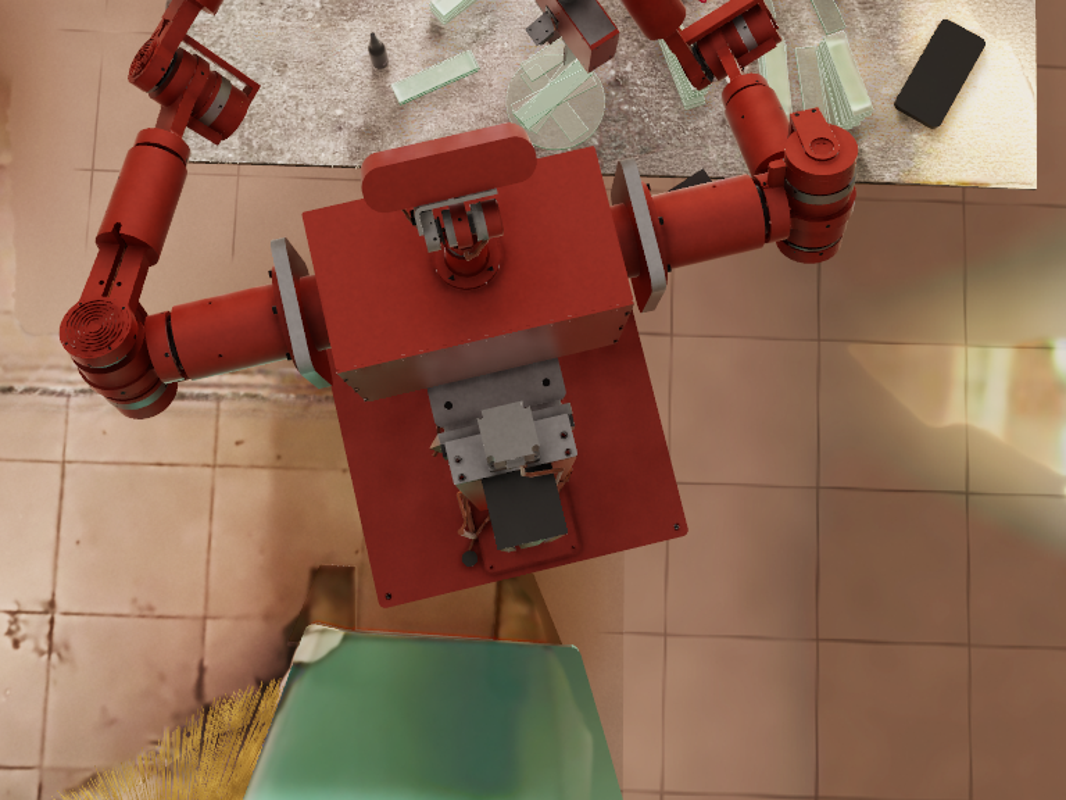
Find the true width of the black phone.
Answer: 0.07 m.
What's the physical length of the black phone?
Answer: 0.16 m.
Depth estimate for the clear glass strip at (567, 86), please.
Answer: 1.68 m.
